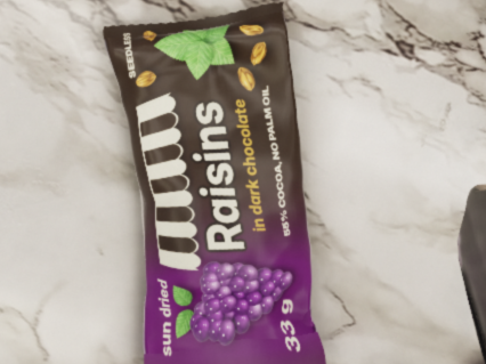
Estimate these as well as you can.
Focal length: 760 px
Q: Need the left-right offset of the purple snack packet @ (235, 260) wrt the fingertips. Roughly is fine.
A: right by 1 cm
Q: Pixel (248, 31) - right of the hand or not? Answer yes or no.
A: yes
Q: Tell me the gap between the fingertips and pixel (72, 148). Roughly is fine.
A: roughly 17 cm
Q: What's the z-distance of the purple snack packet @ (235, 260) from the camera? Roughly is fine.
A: roughly 25 cm
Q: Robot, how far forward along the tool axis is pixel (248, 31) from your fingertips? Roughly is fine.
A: roughly 14 cm
